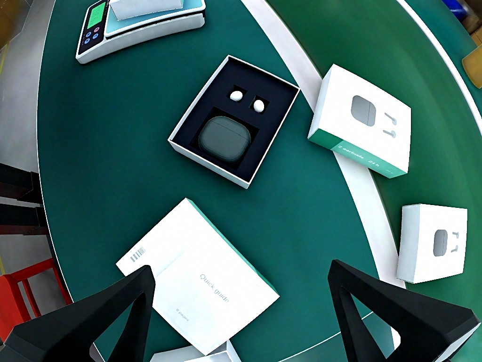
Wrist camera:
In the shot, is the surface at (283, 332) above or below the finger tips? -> below
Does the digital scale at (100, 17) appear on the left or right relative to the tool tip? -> left
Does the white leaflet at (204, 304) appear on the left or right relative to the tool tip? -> left
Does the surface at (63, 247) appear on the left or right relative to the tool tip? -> left
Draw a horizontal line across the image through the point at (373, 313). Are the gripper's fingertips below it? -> no
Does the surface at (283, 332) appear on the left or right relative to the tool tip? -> right
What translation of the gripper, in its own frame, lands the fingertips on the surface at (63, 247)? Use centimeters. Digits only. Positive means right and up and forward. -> -22.3, -7.3, 9.6
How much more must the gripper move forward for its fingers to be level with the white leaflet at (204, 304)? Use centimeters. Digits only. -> 4.9
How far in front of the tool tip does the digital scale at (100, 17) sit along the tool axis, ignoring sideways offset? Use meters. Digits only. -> 0.249
